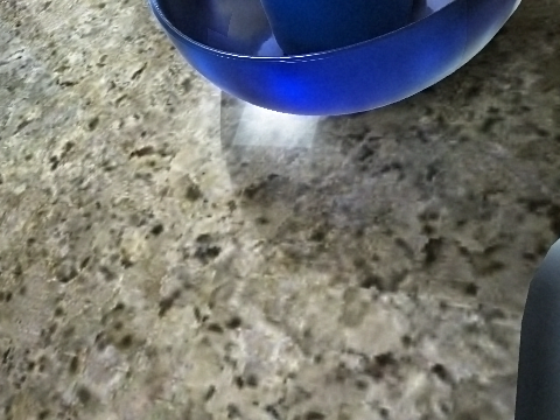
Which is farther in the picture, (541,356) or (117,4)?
(117,4)

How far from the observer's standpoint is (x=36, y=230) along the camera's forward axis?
0.930ft

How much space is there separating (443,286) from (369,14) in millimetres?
125

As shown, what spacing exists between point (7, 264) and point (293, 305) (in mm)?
152

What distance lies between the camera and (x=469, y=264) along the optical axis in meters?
0.21

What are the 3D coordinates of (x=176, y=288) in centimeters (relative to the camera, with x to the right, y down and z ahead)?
(-4.5, 3.4, 24.2)

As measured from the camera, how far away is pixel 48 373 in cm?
23.9

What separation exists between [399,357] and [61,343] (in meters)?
0.14

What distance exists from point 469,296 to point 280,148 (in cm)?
10.8

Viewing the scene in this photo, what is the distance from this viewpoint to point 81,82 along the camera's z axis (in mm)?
335

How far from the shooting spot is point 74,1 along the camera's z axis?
0.38 m

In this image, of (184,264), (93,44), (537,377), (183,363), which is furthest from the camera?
(93,44)

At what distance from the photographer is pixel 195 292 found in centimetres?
23.8

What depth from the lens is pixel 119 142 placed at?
298mm

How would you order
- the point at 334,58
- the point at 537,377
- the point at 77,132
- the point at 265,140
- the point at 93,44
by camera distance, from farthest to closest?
1. the point at 93,44
2. the point at 77,132
3. the point at 265,140
4. the point at 334,58
5. the point at 537,377

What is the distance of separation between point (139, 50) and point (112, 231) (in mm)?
124

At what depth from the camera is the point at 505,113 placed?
0.24 m

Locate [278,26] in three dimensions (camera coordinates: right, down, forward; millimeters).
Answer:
(-1, -88, 270)

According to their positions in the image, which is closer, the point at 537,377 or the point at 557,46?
the point at 537,377

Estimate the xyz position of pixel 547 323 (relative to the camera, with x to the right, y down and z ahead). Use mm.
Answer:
(61, 26, 131)

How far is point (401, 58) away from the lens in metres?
0.20

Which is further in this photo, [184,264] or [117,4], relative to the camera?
[117,4]

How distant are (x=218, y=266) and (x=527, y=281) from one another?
4.72 inches
